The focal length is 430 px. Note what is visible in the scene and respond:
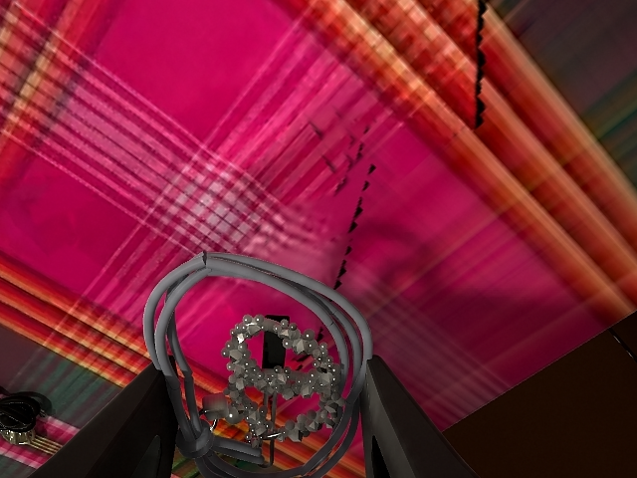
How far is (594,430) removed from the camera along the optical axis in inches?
26.87

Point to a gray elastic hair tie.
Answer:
(189, 440)

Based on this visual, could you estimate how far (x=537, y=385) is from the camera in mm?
790

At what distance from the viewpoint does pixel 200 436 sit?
88 millimetres

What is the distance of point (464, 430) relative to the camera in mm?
845

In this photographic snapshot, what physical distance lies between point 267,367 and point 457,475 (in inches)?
1.71

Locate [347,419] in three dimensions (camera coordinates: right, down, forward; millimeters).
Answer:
(6, 39, 93)

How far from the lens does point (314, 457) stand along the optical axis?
10.0 cm

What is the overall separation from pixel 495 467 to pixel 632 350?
293 mm

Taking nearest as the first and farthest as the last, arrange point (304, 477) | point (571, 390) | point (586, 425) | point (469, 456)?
1. point (304, 477)
2. point (586, 425)
3. point (571, 390)
4. point (469, 456)

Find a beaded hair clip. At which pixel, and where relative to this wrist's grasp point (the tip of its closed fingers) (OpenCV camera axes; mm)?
[331,400], offset (13, 4, -3)

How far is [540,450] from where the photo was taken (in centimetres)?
72.2

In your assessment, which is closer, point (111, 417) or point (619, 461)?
point (111, 417)

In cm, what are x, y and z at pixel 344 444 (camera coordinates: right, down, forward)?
(0.6, 4.7, 9.9)

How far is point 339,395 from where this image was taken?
0.291 feet

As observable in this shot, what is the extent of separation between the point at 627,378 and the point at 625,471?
0.135 m

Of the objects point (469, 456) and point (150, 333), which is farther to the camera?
point (469, 456)

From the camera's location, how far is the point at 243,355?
78 mm

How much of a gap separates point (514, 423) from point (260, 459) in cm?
81.7
